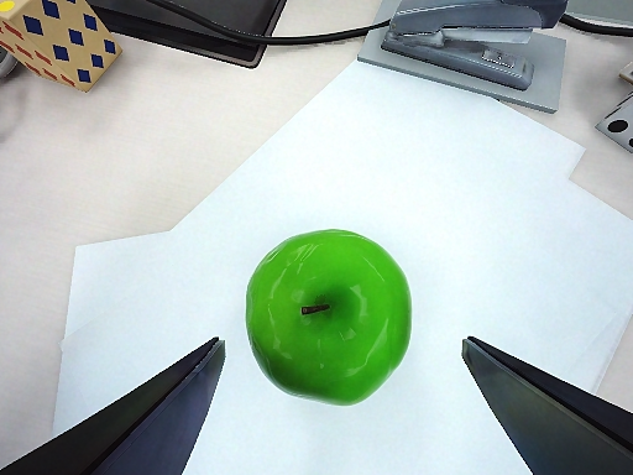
> Estimate depth: the white paper sheets at (x=93, y=272). (Unit: millimetres) Format: JSON
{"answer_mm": 165}
> how far behind the spot at pixel (x=608, y=325), depth-wise, is the flat grey slab at (x=553, y=48)? (Unit: millimetres) Format: JSON
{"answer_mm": 65}
> Estimate how far from the lens the green apple at (x=357, y=329) is. (Unit: millimetres) Format: JSON
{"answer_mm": 88}
> What's the z-distance of the black cable at (x=364, y=31) from the camera? (Unit: millimetres) Format: JSON
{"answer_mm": 226}
> Range to the spot at pixel (x=21, y=345)? (Unit: millimetres) Format: JSON
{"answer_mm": 153}
> Does the spot at pixel (x=429, y=283) appear deeper in the image than the spot at pixel (x=276, y=125)? Format: JSON
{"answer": false}
> Does the spot at pixel (x=448, y=319) appear closer to the camera than the spot at pixel (x=171, y=111) in this picture? Format: JSON
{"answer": true}
> Could you check if the spot at pixel (x=529, y=228) is closer to the camera than 280 mm? Format: JSON
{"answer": true}
